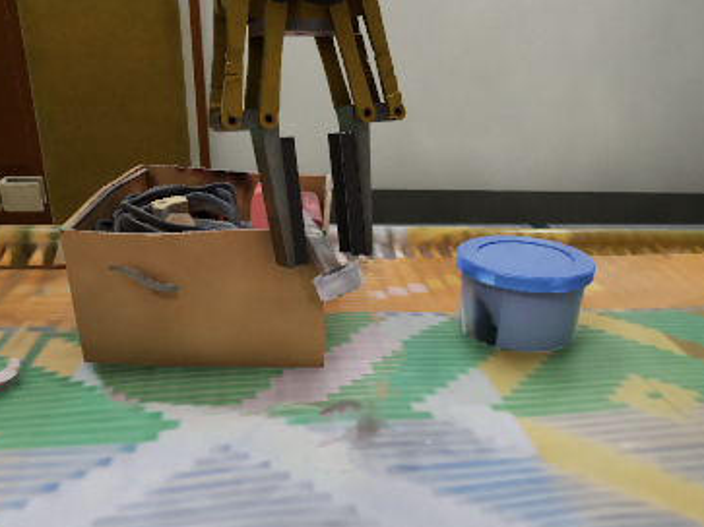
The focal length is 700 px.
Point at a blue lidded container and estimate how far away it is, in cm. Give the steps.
Position in the image: (526, 326)
Edge pixels: (457, 309), (577, 323)
Apparent span = √((577 - 457)² + (323 - 309)²) = 121 px
Actual span ≈ 8.6 cm
Depth = focal length × actual span / apparent span = 700 × 8.6 / 121 = 49.8 cm
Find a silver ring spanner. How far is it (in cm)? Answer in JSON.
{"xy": [338, 274], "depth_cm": 36.1}
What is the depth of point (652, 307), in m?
0.60
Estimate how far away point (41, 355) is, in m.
0.44
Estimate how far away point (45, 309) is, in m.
0.51
